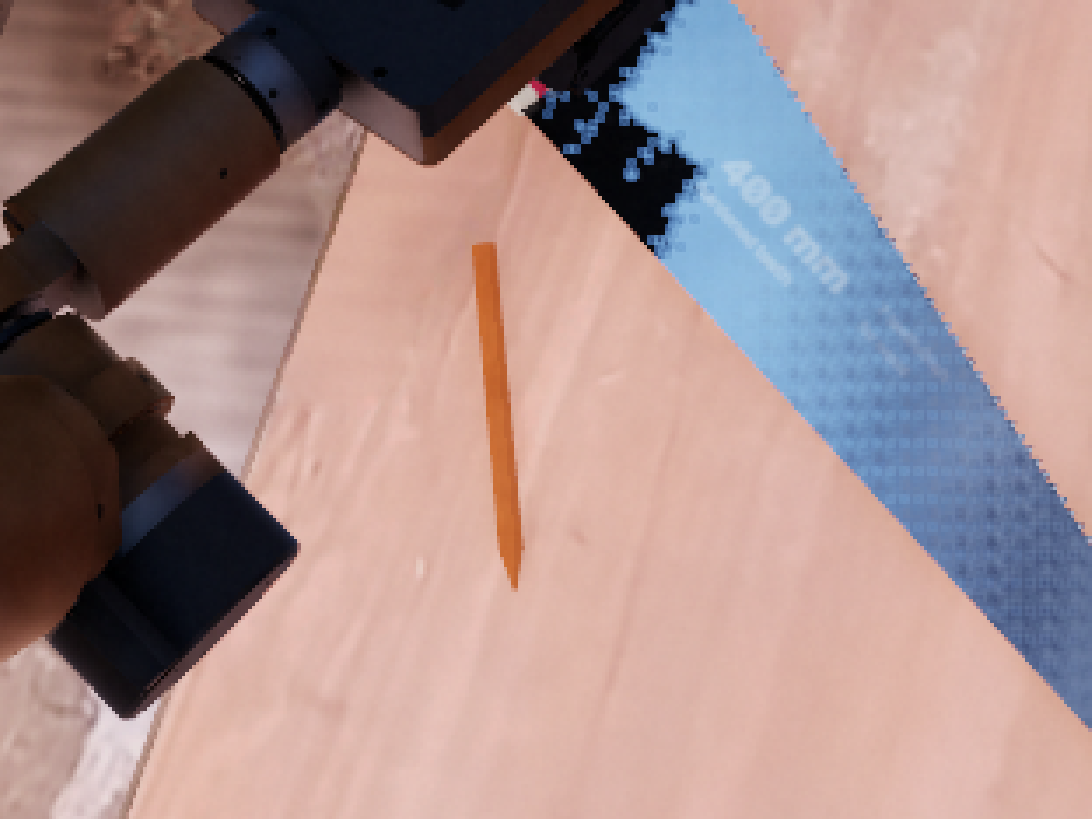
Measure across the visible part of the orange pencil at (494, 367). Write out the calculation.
Physical size ≈ 15.0 cm
Edge pixels: (483, 242), (515, 590)
Apparent size = √((515 − 483)² + (590 − 242)²) = 349 px
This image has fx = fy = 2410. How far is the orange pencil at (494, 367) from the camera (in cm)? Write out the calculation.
Distance from the camera = focal length × physical size / apparent size = 2410 × 15.0 / 349 = 103.6 cm
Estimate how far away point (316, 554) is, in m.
1.020
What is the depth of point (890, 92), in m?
1.068
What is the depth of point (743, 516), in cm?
101.0
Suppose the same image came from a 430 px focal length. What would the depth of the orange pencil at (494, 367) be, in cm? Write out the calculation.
Distance from the camera = focal length × physical size / apparent size = 430 × 15.0 / 349 = 18.5 cm
